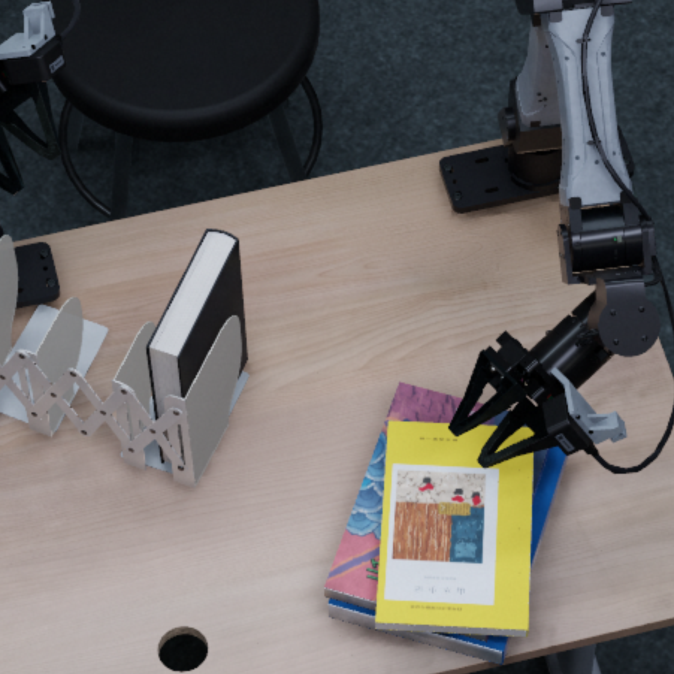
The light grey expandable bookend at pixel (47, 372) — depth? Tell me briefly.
Roughly 2.78 meters.
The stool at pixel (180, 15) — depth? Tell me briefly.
Roughly 3.44 meters.
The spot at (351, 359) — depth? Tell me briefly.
Roughly 2.90 meters.
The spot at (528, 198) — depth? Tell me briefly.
Roughly 2.99 meters.
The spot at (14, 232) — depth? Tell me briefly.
Roughly 3.80 meters.
